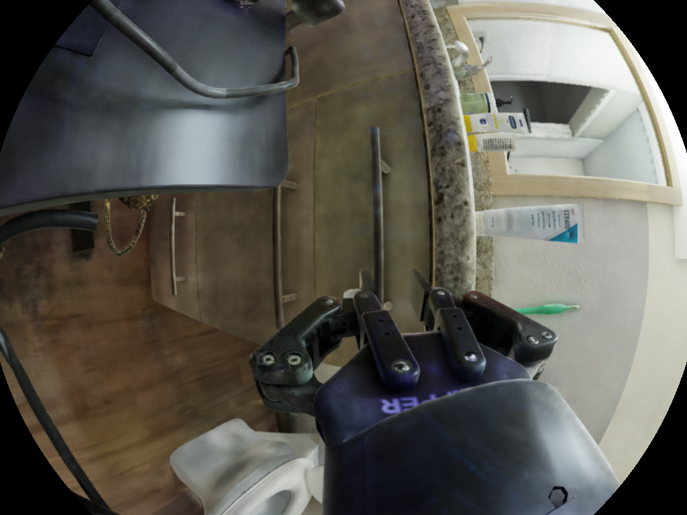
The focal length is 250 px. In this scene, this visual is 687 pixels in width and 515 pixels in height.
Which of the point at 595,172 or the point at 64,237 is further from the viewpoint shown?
the point at 595,172

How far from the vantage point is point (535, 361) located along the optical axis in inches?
3.06

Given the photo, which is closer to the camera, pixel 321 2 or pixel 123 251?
pixel 321 2

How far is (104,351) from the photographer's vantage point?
0.46 metres

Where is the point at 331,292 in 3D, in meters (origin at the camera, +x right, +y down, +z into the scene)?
(-0.014, 0.040, 0.281)

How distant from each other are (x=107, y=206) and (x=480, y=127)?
650 millimetres

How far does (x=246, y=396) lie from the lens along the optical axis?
958 millimetres

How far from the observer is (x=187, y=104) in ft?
0.28

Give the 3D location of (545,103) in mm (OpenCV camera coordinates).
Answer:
(655, -501, 501)

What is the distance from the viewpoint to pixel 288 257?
0.31 m

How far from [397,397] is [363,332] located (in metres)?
0.04

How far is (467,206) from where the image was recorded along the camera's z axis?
179mm

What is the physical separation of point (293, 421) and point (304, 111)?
1295mm

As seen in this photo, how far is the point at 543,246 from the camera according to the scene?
561 millimetres

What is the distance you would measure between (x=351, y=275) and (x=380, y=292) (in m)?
0.06

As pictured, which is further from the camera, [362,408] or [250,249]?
[250,249]

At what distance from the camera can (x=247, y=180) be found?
0.12m
